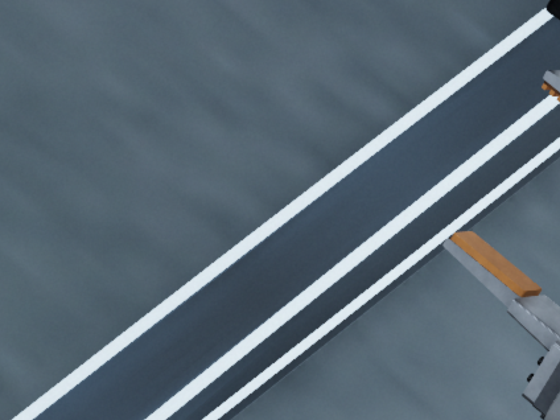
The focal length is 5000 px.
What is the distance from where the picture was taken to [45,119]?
300.0 centimetres

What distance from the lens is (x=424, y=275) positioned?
2.918 meters

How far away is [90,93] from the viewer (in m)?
3.012

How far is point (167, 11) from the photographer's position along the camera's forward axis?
305.3cm

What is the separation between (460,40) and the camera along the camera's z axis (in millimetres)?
3033

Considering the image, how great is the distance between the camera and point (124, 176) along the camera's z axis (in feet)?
9.745

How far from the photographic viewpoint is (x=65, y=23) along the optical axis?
10.000 ft

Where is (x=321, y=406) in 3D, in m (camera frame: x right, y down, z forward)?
(0.024, 0.112, 2.859)

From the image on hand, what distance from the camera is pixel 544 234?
2935mm

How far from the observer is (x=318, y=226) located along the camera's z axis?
2.865m

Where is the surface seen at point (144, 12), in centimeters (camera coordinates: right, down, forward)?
(-8.2, -12.0, 305.2)
